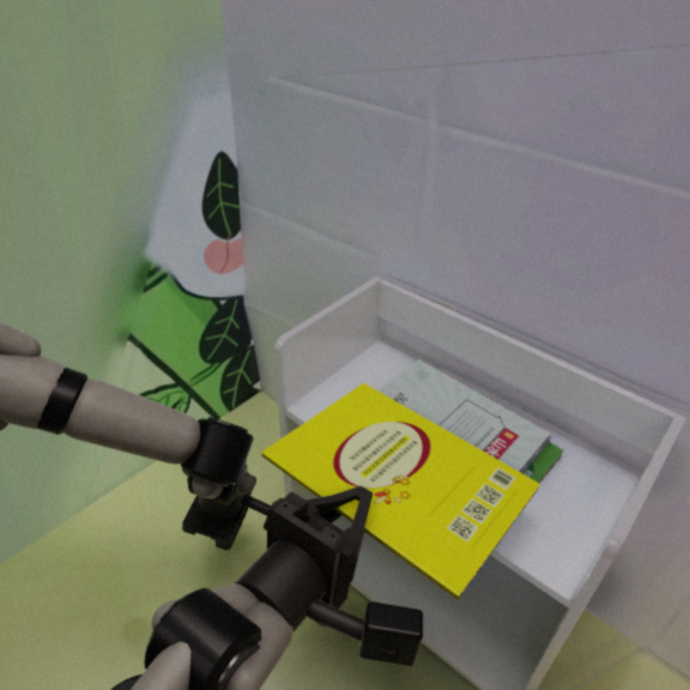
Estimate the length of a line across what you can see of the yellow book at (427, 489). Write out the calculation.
Real span ≈ 22.2 cm
Opposite edges: (321, 411), (499, 542)
Span in pixels = √((499 − 321)² + (542 − 411)²) = 221 px
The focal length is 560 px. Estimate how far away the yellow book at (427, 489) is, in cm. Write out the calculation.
Depth = focal length × real span ÷ span in pixels = 560 × 22.2 ÷ 221 = 56.3 cm
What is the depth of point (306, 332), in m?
0.655
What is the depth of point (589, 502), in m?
0.599
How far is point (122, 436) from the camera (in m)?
0.545
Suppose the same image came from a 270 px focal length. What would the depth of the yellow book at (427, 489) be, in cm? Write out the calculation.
Depth = focal length × real span ÷ span in pixels = 270 × 22.2 ÷ 221 = 27.1 cm
